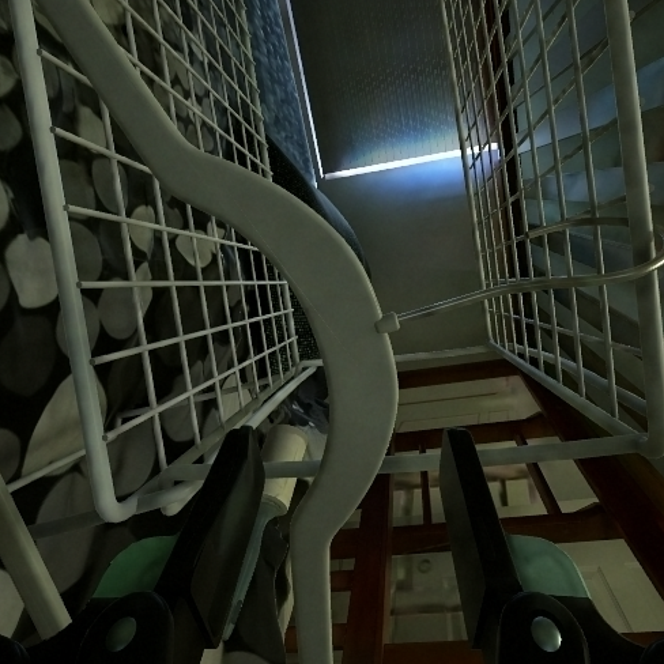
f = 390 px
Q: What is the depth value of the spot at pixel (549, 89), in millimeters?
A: 155 mm.
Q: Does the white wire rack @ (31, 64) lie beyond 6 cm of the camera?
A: Yes.
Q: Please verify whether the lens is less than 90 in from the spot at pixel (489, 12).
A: Yes.
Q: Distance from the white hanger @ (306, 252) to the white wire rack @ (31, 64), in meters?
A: 0.118 m.
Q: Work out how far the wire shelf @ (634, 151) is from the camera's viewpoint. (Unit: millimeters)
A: 103 mm.
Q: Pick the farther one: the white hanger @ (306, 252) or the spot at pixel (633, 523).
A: The spot at pixel (633, 523).
